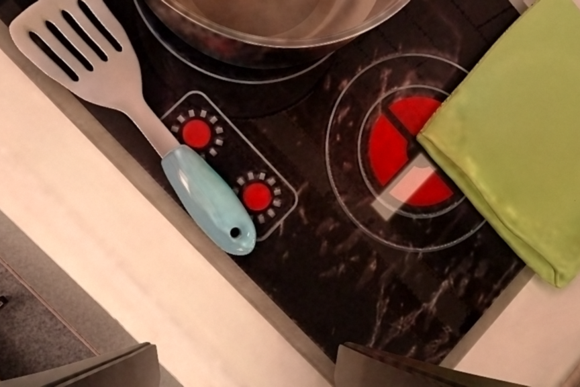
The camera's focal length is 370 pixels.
Prompt: Is the slotted spatula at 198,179 further left than the gripper is? True or false?
Response: true

Prompt: How far across, left or right, is the surface at 381,240 from the jaws?
Response: 0.062 metres to the right

Prompt: Fingertips to the surface at 509,14, what's the distance?
Response: 0.203 metres

Prompt: Sideways move to line up with the surface at 534,229, please.
Response: 0.134 metres to the right

Prompt: Relative to the claw's center line in the wrist camera, how far up or down is the slotted spatula?
Response: 0.012 metres up

Prompt: how far till the fingertips are even with the slotted spatula
Response: 0.076 metres

Prompt: In the direction the gripper is pointing, how far off is the surface at 534,229?
Response: 0.087 metres

